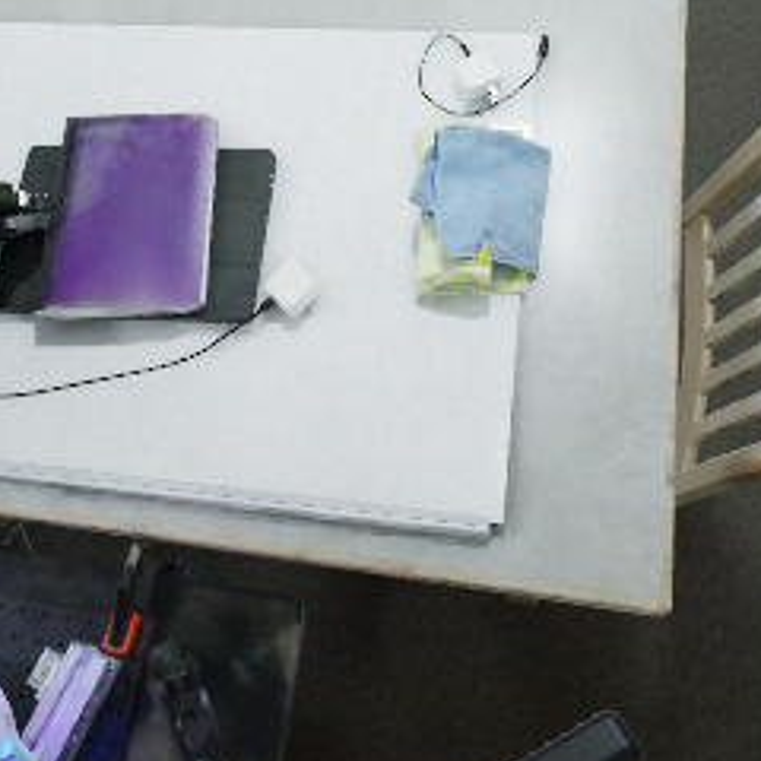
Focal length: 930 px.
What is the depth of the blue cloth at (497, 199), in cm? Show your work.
Physical span ≈ 14.9 cm
Edge pixels: (412, 181), (545, 209)
Span in pixels = √((545 - 412)² + (209 - 181)²) = 136 px
Depth = focal length · physical span / span in pixels = 930 · 14.9 / 136 = 101.9 cm
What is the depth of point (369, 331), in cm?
98.3
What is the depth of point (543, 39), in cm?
109.8
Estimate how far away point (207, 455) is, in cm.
94.8
